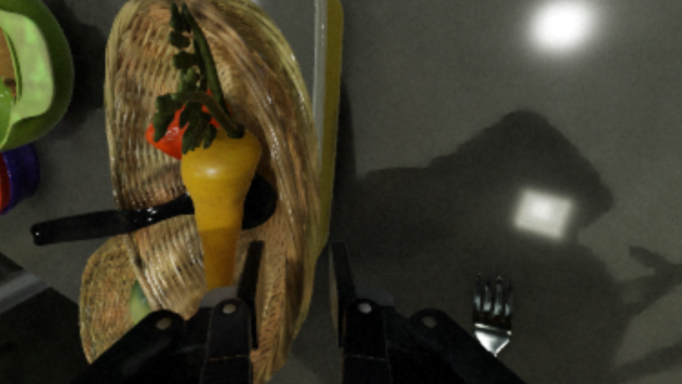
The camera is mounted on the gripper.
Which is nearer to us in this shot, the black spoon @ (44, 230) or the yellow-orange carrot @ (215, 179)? yellow-orange carrot
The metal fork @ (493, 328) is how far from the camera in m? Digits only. 0.291
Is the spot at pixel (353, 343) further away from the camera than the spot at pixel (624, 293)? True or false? False.
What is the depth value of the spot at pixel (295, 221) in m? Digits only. 0.139
